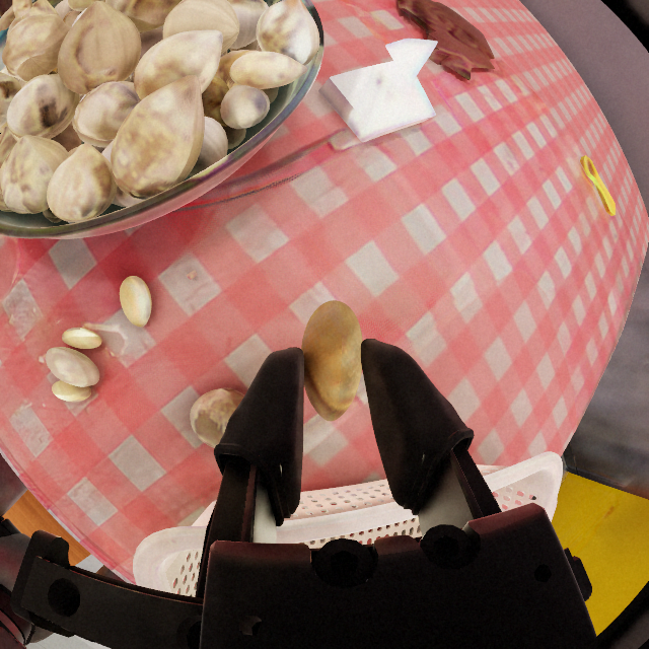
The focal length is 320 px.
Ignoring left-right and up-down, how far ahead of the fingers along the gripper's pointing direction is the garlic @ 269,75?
3.3 in
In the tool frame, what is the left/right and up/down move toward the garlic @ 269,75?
left: 1.0 in / up: 4.0 in
